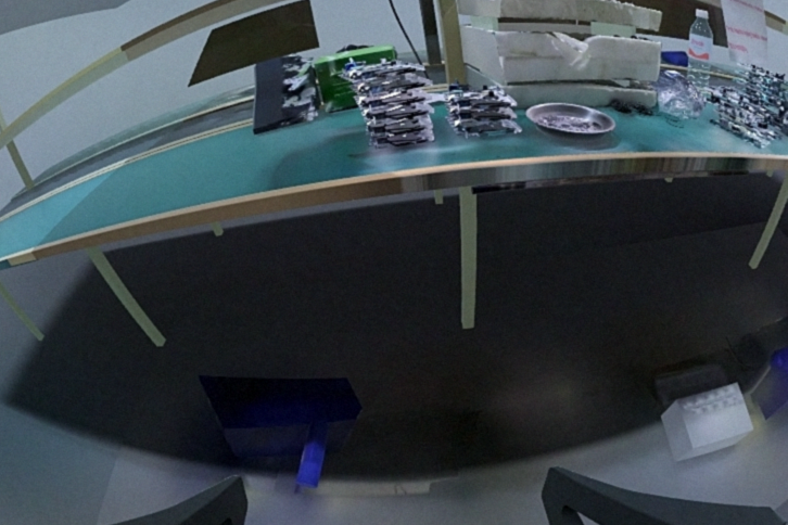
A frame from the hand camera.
In the direction the gripper is pointing, how far off is the metal dish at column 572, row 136, in inches? No need to be exact.
12 in.
What 3D move, in the hand's own frame, puts the fingertips on the point at column 488, row 117, in inches? No need to be exact.
6 in to the right, then 9 in up, then 14 in forward.
Give me the in-plane correction for aiming the gripper at the metal dish. I need it in inches. No need to be exact.
10 in to the right, then 8 in up.
To get the tool pointing straight at the point at column 416, row 136, which way do I go and by how much, in inches? No need to be exact.
2 in to the right, then 8 in up.
How far does the point at column 416, row 136 lie from the point of view of this shot, in inches? No need to be exact.
18 in.
